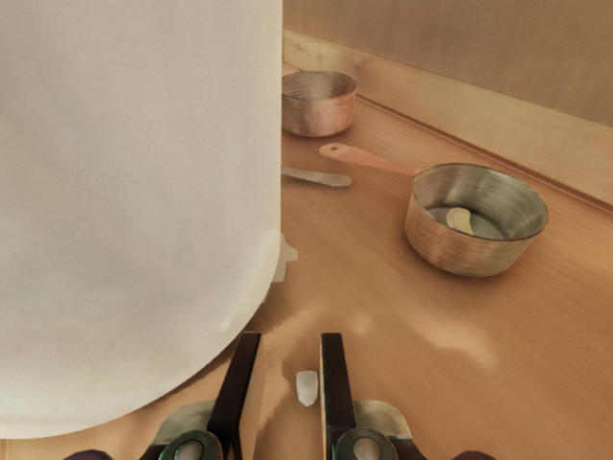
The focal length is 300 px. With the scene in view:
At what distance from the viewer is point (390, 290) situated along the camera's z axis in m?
0.146

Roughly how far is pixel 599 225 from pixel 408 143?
134 millimetres

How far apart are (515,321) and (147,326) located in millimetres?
147

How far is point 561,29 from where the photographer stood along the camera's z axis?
0.172 m

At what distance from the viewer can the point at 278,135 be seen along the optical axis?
10.0 centimetres

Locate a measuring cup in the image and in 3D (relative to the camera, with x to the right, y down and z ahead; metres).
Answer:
[303, 88], at (-0.003, -0.138, 0.292)

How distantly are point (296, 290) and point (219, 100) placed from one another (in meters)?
0.104

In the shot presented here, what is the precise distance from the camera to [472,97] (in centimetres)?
22.6

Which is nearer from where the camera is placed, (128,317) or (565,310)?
(128,317)

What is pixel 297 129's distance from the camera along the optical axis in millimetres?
256

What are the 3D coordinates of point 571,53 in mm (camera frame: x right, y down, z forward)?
(153, -102, 172)

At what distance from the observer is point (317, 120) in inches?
9.67

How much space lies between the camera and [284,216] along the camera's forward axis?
0.611 ft

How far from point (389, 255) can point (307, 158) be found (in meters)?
0.110

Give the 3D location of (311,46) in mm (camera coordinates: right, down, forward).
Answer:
(6, -219, 356)

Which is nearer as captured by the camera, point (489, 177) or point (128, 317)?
point (128, 317)

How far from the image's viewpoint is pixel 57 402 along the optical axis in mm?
81

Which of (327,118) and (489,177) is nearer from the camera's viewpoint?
(489,177)
